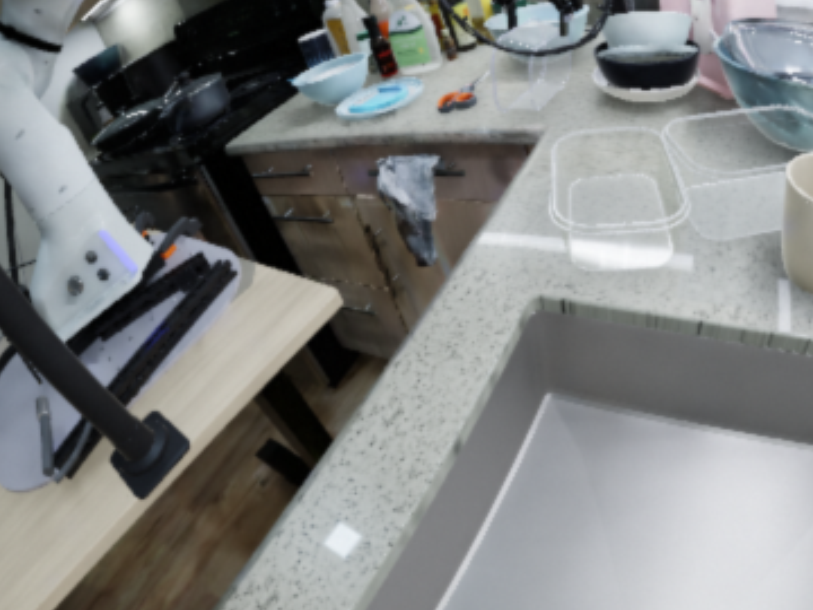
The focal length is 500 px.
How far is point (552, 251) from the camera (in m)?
0.469
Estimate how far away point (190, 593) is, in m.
1.144
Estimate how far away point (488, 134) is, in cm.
73.3
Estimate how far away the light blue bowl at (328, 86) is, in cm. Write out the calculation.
Physical span ≈ 15.6 cm
Edges: (304, 96), (368, 64)
Span in pixels = √((368 - 304)² + (96 - 64)²) = 72 px
Depth = focal length × physical span / span in pixels = 500 × 15.6 / 72 = 108.3 cm
